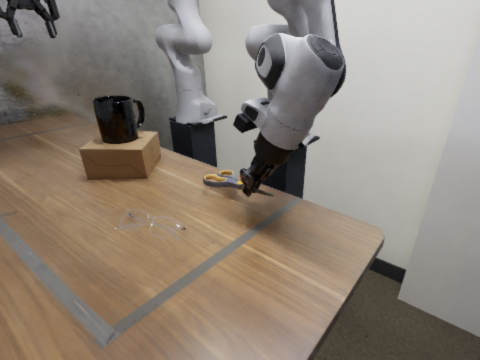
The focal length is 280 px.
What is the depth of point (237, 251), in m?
0.516
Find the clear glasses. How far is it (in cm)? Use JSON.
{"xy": [168, 230], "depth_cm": 52.7}
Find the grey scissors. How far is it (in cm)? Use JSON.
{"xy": [234, 182], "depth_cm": 66.8}
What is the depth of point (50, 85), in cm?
124.7
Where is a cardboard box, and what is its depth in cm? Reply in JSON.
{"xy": [120, 164], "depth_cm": 73.5}
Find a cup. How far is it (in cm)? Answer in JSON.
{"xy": [118, 124], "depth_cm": 72.4}
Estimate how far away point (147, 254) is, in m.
0.502
